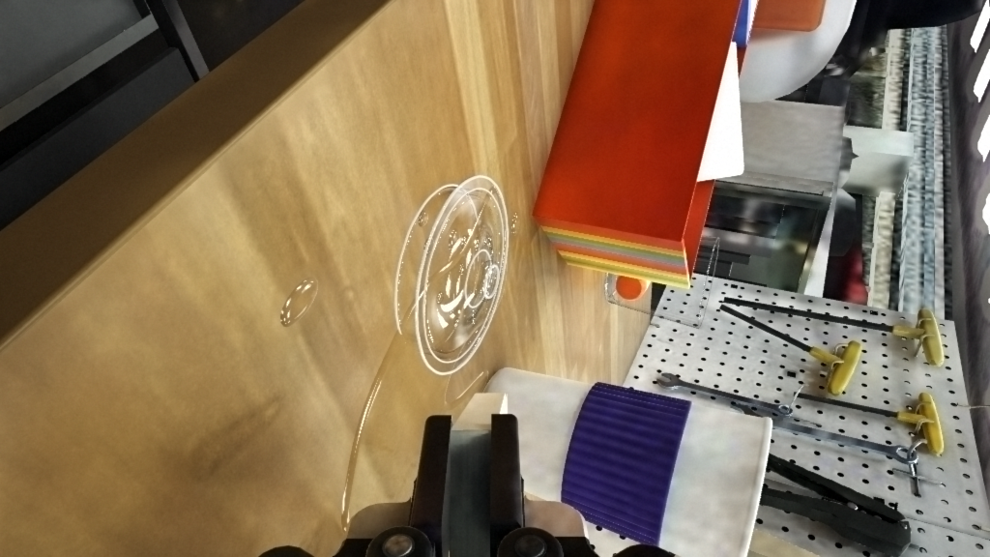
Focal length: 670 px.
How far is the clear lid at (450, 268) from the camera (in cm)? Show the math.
Real span ≈ 8.7 cm
Edge pixels: (431, 370), (469, 177)
Apparent span = √((469 − 431)² + (370 − 177)²) = 197 px
Distance = focal length × real span ÷ apparent span = 670 × 8.7 ÷ 197 = 29.6 cm
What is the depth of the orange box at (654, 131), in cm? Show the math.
Real span ≈ 9.3 cm
Edge pixels: (562, 110), (705, 144)
Apparent span = √((705 − 562)² + (144 − 110)²) = 147 px
Distance = focal length × real span ÷ apparent span = 670 × 9.3 ÷ 147 = 42.4 cm
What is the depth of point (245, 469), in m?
0.218
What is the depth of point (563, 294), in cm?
53.1
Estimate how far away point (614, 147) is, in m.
0.420
